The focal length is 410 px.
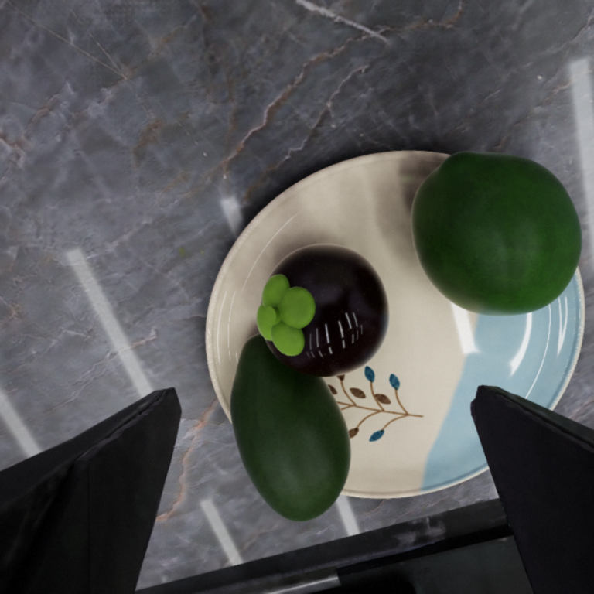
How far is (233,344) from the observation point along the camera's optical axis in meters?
0.235

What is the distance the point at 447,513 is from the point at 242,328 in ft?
0.680

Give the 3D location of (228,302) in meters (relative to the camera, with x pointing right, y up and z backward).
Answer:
(-0.038, -0.003, -0.224)

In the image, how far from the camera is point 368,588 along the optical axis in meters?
0.298

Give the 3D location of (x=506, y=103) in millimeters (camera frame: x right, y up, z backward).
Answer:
(105, 97, -205)

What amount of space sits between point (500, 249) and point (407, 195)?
0.225 ft

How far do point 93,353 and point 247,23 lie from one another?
0.199 metres

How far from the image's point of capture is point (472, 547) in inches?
11.58

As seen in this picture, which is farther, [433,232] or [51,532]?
[433,232]

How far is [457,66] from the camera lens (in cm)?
20.0

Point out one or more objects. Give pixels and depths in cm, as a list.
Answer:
- dark purple mangosteen (298, 319): 16.9 cm
- large green fruit (513, 209): 15.2 cm
- dark green avocado (289, 457): 19.2 cm

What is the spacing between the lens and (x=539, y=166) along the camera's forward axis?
0.162 metres

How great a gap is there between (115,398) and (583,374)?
11.48 inches

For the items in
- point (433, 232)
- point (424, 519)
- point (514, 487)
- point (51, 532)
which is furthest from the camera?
point (424, 519)

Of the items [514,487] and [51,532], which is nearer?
[51,532]

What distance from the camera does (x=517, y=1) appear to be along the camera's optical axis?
0.191 m

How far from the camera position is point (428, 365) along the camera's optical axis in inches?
9.57

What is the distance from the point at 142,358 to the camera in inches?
9.77
